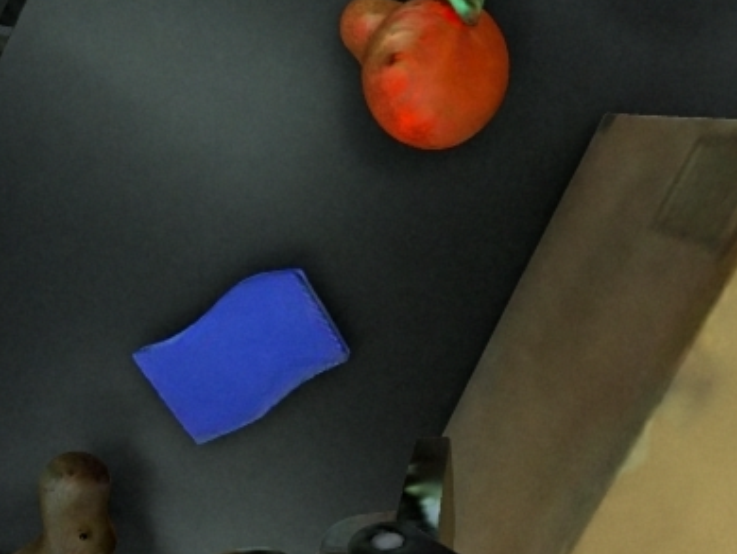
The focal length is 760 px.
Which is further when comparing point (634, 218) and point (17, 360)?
point (17, 360)

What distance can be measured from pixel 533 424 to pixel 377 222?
0.638 feet

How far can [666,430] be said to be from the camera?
20.8 centimetres

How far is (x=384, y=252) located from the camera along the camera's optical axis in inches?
18.63

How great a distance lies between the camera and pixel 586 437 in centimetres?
24.7

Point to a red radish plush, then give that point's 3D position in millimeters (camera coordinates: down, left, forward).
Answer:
(433, 44), at (-114, -34, 382)

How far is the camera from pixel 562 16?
43.4 cm

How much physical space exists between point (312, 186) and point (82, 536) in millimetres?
250

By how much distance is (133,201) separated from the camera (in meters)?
0.479

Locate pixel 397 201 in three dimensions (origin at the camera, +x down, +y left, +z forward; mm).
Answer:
(-45, -19, 466)

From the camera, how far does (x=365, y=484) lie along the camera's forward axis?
50.9cm

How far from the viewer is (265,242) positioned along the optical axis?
478mm

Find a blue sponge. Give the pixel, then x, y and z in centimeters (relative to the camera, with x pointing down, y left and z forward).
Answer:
(244, 335), at (3.6, 7.2, 47.1)

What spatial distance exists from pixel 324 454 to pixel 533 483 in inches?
9.76

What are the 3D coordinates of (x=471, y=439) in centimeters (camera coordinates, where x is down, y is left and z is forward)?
(9.0, -5.7, 40.8)

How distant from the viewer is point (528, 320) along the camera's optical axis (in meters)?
0.401

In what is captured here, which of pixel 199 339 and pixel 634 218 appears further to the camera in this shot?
pixel 199 339

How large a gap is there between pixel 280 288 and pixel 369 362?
0.247ft
